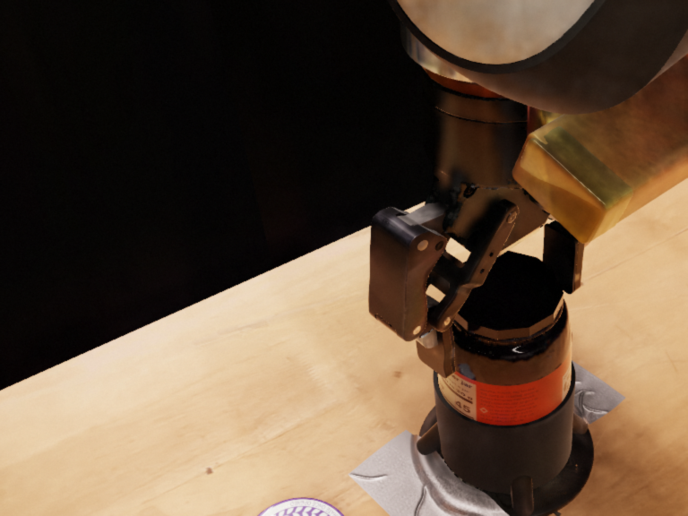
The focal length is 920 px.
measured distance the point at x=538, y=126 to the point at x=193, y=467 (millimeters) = 350
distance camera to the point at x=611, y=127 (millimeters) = 314
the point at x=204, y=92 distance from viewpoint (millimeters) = 832
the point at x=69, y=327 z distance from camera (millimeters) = 963
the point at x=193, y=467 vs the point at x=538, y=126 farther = point at x=193, y=467
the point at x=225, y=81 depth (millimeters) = 829
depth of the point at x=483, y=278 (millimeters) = 424
